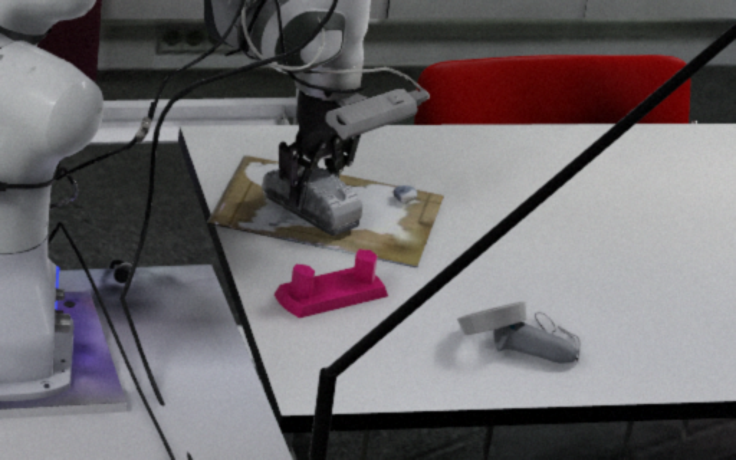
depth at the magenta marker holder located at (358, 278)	3.37 meters
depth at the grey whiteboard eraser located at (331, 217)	3.47 meters
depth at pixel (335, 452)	4.36 meters
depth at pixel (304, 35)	3.29 meters
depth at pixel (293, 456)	4.14 meters
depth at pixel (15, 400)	3.02 meters
